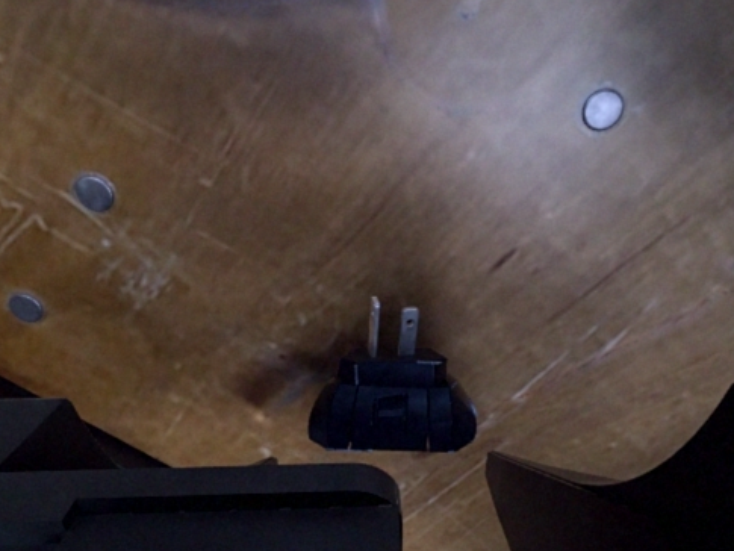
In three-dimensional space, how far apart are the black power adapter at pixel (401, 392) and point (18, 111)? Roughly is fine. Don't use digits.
seven inches

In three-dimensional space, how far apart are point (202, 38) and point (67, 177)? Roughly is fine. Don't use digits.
three inches

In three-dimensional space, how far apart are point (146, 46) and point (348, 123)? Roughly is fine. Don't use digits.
three inches

